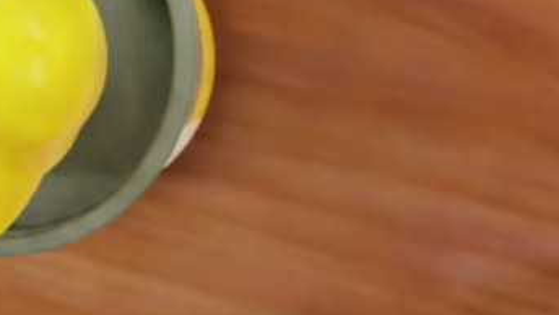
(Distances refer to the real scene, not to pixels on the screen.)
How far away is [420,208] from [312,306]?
3.4 centimetres

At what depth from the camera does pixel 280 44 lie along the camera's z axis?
18.6 cm

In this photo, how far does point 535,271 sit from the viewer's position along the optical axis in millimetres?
191

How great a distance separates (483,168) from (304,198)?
4.1cm

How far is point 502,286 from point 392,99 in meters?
0.050

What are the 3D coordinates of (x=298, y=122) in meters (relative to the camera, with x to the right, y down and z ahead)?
(0.004, -0.008, 0.188)

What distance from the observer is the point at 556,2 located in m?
0.185

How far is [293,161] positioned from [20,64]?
0.363ft

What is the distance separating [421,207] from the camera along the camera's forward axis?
0.190m

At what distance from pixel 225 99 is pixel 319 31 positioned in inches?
1.01

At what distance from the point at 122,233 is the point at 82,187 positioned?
0.171 ft

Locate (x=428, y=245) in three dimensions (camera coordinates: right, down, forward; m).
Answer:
(0.034, 0.020, 0.191)

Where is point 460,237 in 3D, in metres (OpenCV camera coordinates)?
(0.042, 0.019, 0.190)

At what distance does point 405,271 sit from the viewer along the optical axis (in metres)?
0.191

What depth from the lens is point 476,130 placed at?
0.188 m

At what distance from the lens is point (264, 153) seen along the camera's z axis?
18.9 cm

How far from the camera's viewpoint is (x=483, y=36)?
0.611 feet

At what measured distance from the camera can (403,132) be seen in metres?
0.188
